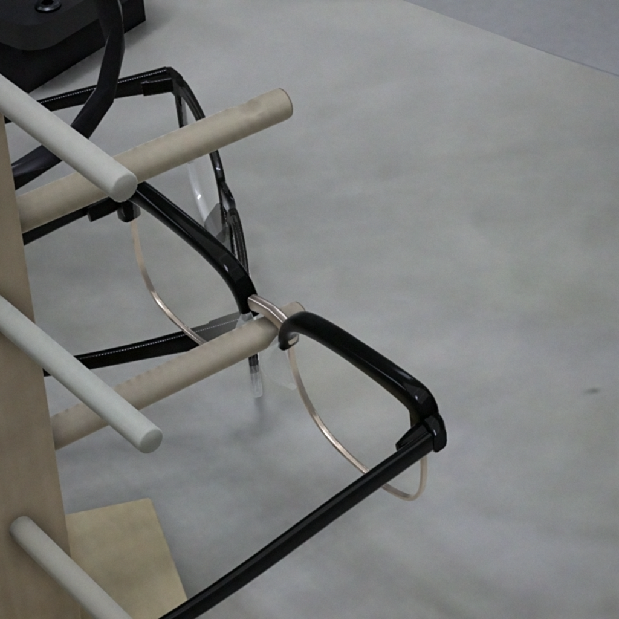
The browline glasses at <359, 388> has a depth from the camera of 55 centimetres.
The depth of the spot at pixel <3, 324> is 49 centimetres.
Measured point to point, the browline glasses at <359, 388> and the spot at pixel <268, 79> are 29 centimetres apart.
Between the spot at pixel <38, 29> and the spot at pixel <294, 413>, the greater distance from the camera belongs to the spot at pixel <38, 29>.
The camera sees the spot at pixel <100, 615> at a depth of 51 centimetres.
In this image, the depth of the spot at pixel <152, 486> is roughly 65 centimetres.
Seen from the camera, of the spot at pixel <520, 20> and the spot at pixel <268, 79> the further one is the spot at pixel <520, 20>.
